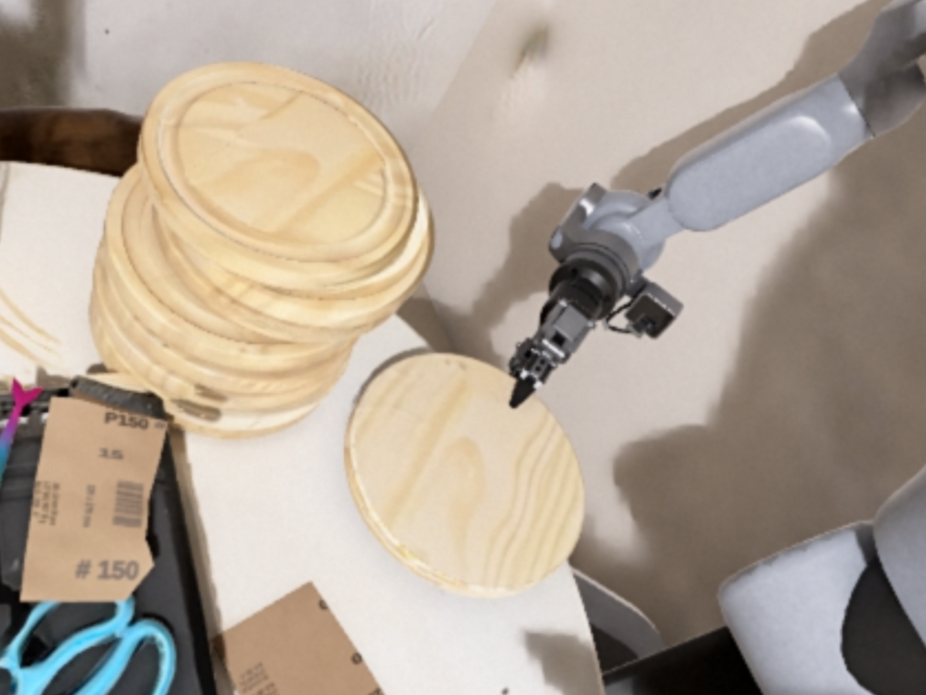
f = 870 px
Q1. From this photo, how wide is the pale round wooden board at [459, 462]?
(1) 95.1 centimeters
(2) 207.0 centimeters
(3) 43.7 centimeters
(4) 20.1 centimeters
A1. (4)

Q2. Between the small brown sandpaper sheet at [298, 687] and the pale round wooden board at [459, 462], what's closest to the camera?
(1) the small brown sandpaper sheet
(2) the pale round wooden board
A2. (1)

